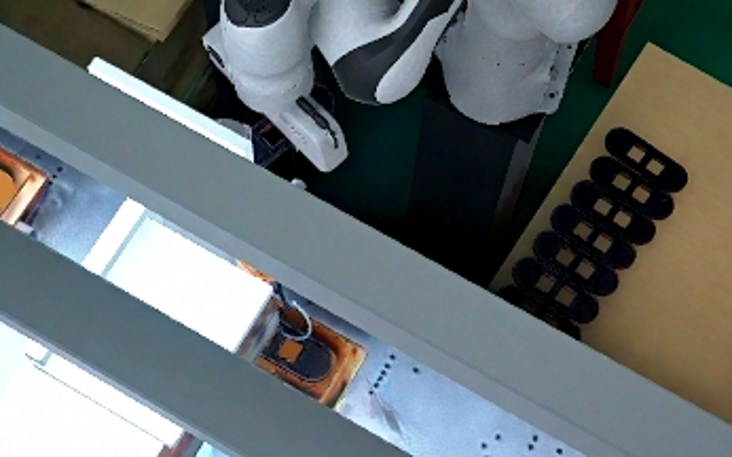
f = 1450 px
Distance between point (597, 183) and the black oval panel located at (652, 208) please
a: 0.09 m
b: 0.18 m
a
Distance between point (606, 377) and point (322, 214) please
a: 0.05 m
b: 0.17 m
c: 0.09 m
b
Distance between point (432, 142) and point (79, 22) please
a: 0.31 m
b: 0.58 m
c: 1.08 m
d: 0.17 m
b
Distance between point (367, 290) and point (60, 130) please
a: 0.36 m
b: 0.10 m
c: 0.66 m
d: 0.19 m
d
